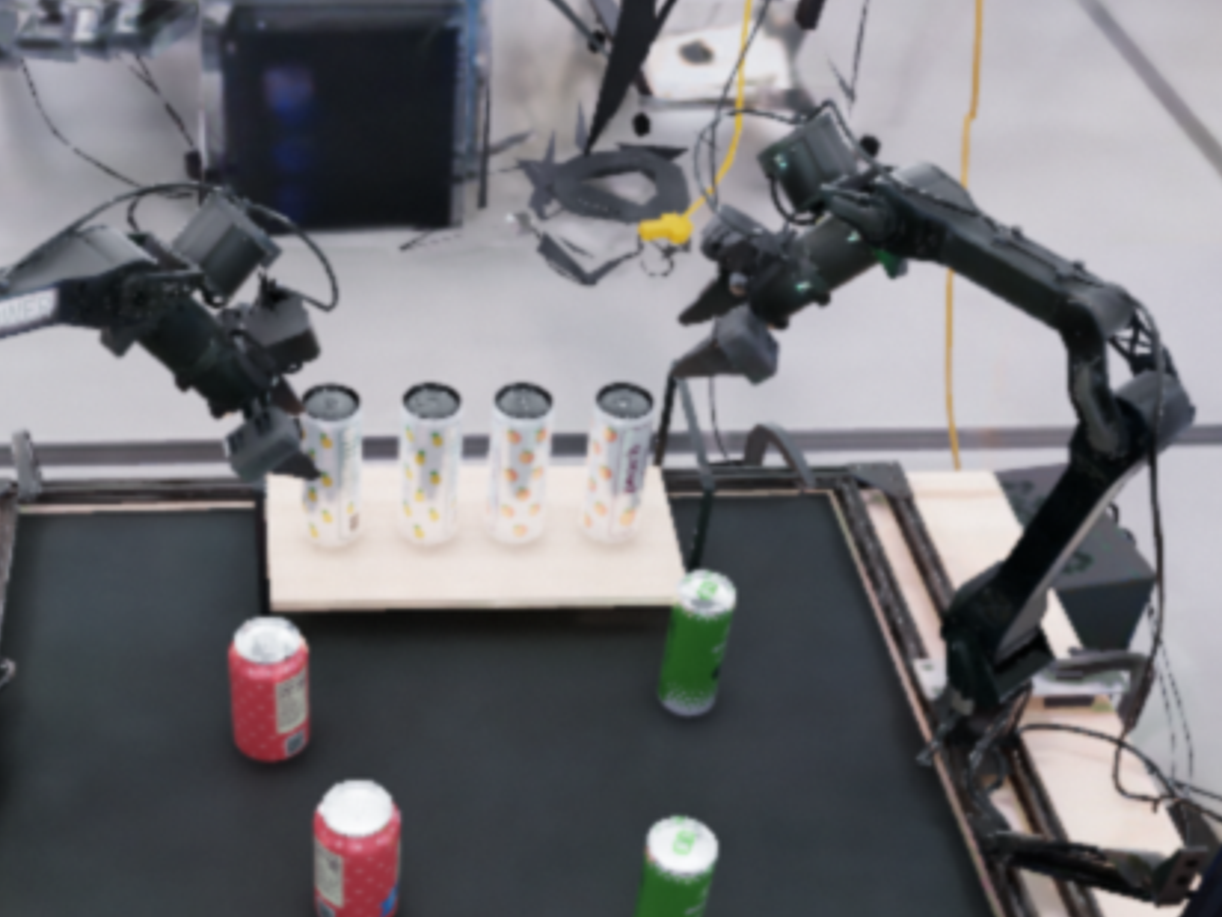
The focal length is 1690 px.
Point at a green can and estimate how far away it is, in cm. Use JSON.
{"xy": [680, 841], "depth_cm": 126.2}
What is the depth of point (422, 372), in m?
3.358
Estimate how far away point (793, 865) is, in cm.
141.9
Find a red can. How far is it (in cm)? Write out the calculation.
Location: (259, 725)
Edge pixels: (268, 618), (268, 759)
Apparent size = 759 - 618 = 141 px
Actual size: about 12.5 cm
Depth = focal length * actual size / apparent size = 1690 * 12.5 / 141 = 149.8 cm
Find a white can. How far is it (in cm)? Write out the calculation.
Location: (505, 491)
Edge pixels: (510, 542), (525, 383)
Apparent size = sqrt((525 - 510)^2 + (542 - 383)^2) = 160 px
Actual size: about 15.7 cm
Depth = focal length * actual size / apparent size = 1690 * 15.7 / 160 = 165.8 cm
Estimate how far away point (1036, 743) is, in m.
1.548
